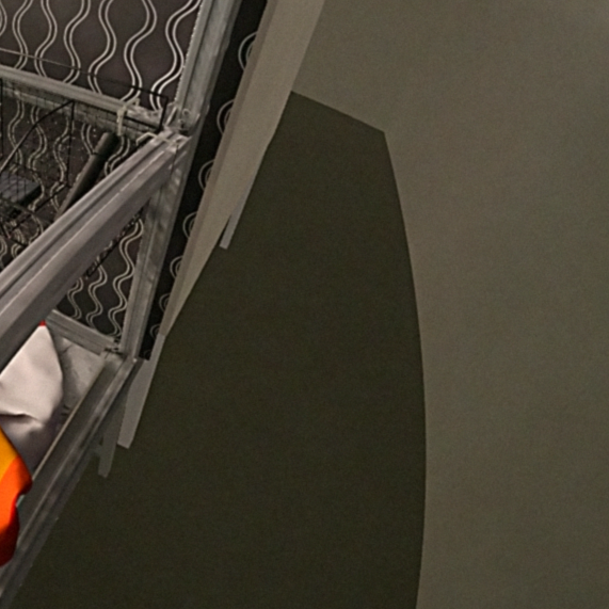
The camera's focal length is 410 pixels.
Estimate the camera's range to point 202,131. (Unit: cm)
42.1
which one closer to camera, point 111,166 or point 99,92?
point 99,92
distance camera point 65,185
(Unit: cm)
43.1
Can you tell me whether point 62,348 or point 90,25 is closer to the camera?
point 90,25
